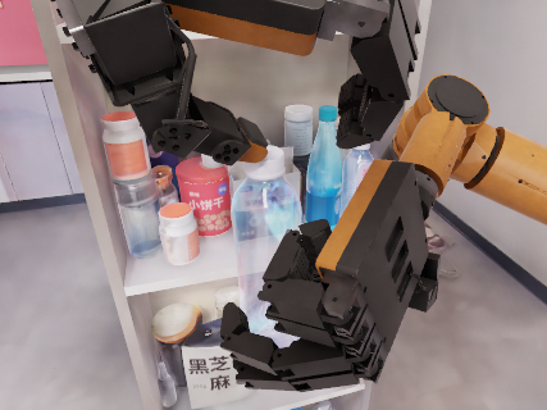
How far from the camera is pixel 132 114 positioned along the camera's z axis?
0.606 metres

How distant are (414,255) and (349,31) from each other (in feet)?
0.772

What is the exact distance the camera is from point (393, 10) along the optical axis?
0.633ft

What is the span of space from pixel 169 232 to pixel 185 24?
1.548 feet

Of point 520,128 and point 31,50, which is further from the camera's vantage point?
point 520,128

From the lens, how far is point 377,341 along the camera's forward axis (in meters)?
0.316

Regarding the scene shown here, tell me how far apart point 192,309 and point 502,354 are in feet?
4.255

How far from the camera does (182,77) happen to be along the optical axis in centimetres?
19.2

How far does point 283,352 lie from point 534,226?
1.891 m

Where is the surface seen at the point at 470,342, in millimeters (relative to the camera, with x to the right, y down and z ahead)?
(794, 554, 1589)

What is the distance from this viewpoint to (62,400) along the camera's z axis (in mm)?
1429

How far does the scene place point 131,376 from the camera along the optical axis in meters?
1.506

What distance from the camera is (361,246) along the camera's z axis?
11.12 inches

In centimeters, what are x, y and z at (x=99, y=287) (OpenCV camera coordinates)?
(-82.0, 39.0, 193.9)

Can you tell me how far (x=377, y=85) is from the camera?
0.225 m

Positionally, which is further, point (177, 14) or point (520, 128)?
point (520, 128)

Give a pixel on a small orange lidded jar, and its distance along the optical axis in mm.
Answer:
(177, 247), 649 mm

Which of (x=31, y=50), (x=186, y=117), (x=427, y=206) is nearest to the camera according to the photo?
(x=186, y=117)
